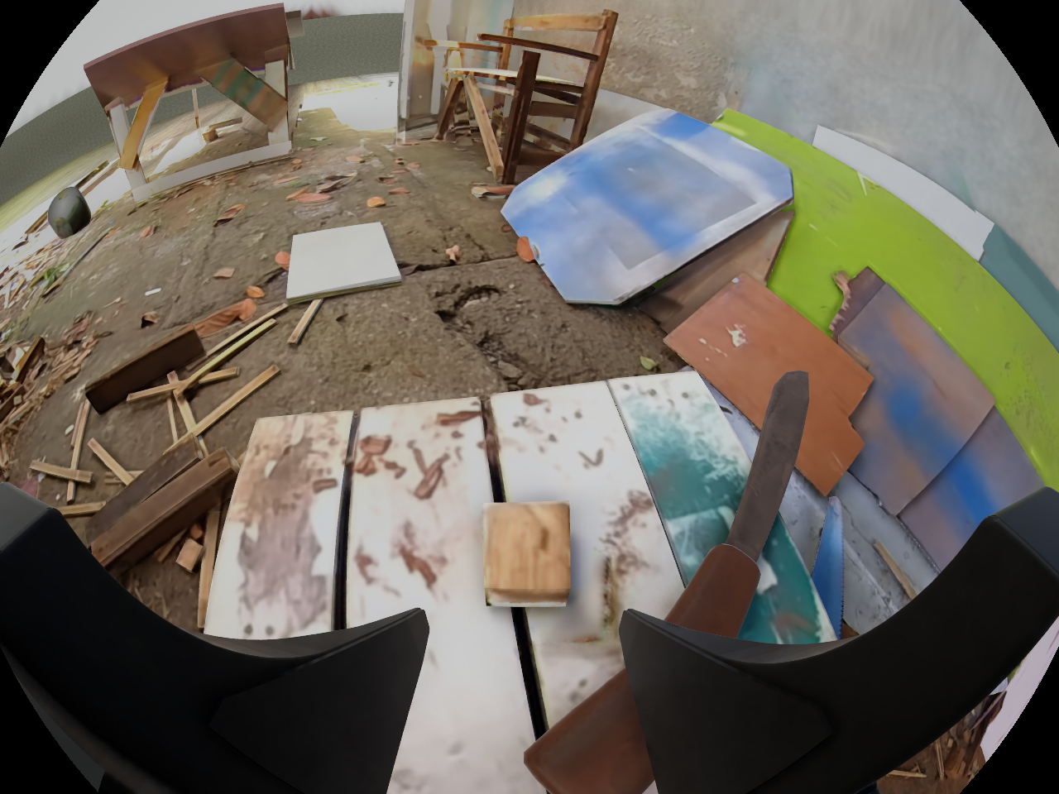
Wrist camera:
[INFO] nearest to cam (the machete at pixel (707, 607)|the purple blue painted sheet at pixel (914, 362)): machete
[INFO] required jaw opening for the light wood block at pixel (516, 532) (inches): 1.5
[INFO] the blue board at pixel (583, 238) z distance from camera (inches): 39.3
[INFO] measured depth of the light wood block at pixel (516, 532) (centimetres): 18.0
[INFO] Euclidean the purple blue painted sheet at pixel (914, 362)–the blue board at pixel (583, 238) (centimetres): 87.4
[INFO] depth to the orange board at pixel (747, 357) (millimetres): 757
